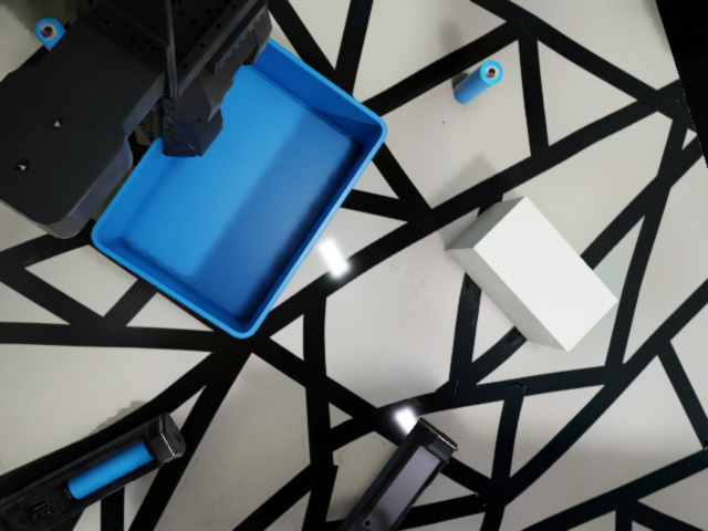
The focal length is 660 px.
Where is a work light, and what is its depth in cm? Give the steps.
Location: (33, 508)
Endpoints: (78, 459), (100, 499)
Apparent span = sqrt((100 - 78)**2 + (499 - 459)**2) = 46 px
Physical span ~ 3.6 cm
Depth = focal length * physical span / apparent span = 660 * 3.6 / 46 = 51.7 cm
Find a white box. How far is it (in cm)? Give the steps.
Location: (518, 256)
Endpoints: (479, 215), (586, 332)
Apparent span = sqrt((586 - 479)**2 + (332 - 215)**2) = 159 px
Physical span ~ 12.6 cm
Depth = focal length * physical span / apparent span = 660 * 12.6 / 159 = 52.3 cm
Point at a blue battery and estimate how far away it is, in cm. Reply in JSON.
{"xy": [113, 464], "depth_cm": 50.4}
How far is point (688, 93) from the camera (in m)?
1.017
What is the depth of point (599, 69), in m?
0.594
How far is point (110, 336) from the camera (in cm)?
52.8
